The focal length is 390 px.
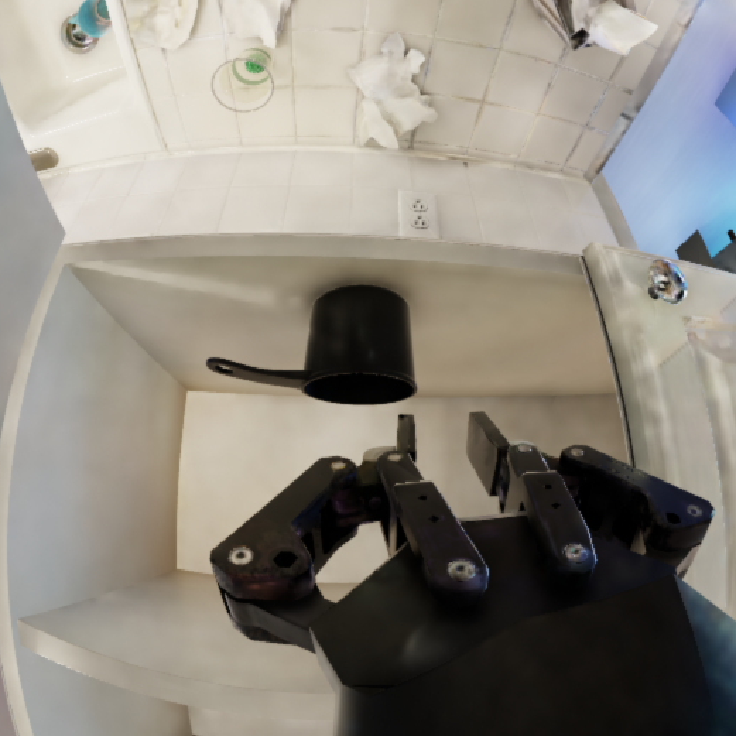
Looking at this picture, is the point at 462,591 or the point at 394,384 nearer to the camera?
the point at 462,591

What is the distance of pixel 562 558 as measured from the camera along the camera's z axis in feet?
0.22

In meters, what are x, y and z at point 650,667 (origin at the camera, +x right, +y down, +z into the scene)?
(0.031, 0.034, 0.025)

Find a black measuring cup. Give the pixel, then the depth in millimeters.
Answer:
(363, 368), 217 millimeters

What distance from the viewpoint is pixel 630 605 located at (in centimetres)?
3.4

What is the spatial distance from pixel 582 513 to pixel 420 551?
7.9cm

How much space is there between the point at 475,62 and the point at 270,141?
1.336 ft

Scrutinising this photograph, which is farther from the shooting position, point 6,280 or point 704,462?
point 704,462

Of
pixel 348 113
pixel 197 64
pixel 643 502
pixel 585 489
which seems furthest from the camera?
pixel 348 113

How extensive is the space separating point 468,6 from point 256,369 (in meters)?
0.60

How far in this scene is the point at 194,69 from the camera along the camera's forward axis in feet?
1.53

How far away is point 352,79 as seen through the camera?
0.52m

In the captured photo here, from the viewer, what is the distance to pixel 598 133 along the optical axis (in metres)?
0.57

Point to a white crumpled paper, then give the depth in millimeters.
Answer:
(392, 85), 515 millimeters

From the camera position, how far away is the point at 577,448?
0.391ft

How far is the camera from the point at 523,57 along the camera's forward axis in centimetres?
45.0

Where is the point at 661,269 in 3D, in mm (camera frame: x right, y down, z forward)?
(180, -58, 182)

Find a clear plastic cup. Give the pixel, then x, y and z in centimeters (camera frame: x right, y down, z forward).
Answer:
[256, 88], at (-18.1, -43.5, 47.6)

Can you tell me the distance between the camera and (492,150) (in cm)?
65.4

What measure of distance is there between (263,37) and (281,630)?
0.67 metres
